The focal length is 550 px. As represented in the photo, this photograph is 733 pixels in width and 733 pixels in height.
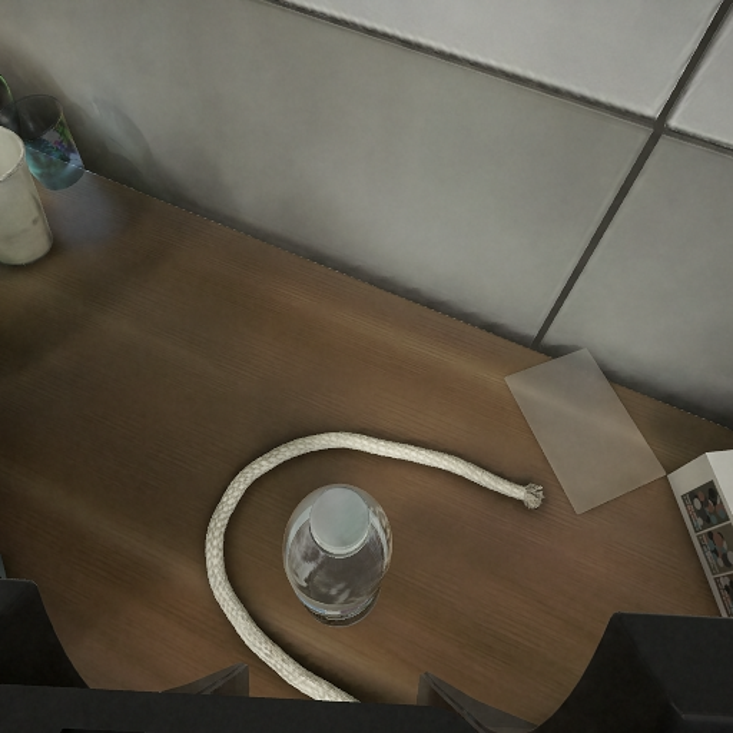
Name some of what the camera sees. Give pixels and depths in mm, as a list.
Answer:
- thick white rope (228, 599): 407 mm
- translucent flat sheet (586, 404): 508 mm

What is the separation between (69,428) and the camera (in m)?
0.481

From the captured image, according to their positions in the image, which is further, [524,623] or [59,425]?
[59,425]

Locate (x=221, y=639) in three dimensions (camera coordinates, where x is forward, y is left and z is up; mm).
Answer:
(406, 106, -200)

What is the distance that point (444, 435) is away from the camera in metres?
0.490

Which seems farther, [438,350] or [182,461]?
[438,350]

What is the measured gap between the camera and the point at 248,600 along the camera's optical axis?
0.419 meters

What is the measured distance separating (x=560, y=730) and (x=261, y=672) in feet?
1.282

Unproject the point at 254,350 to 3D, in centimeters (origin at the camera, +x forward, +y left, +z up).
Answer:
(52.6, 10.7, 1.6)

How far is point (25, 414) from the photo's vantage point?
48.6cm

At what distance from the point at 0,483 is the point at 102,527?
0.097m

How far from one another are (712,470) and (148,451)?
453 mm

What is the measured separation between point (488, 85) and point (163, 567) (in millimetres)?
428

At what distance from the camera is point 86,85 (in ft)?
1.903

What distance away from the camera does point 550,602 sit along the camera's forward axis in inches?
16.76

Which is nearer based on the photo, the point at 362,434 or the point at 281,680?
the point at 281,680

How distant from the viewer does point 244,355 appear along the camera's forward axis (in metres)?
0.523

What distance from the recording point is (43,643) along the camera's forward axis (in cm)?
5.3
